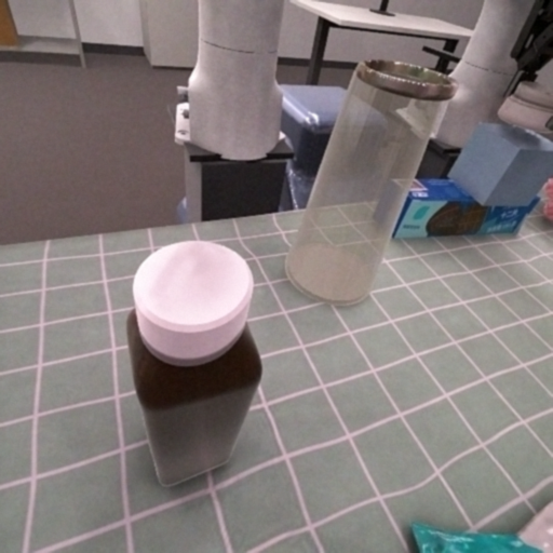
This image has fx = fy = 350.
Taking depth into account, the spot at (323, 372) and the dark brown bottle at (189, 318) are 8.3 in apart.
The estimated distance from the light blue cube at (506, 170) to the small round jar at (526, 113) is 2.3 in.
Of the dark brown bottle at (189, 318) and the spot at (502, 228), the one in front from the camera's view is the dark brown bottle at (189, 318).
The small round jar at (526, 113) sits deeper in the scene than the clear glass vase at (399, 134), by 5.3 in.
A string stretched from the clear glass vase at (399, 134) to the spot at (489, 461) would measure 9.7 in.
From the spot at (210, 167) to the spot at (502, 228) it is 17.0 in.
distance from the spot at (23, 246) to the spot at (455, 456) is roughly 16.6 in
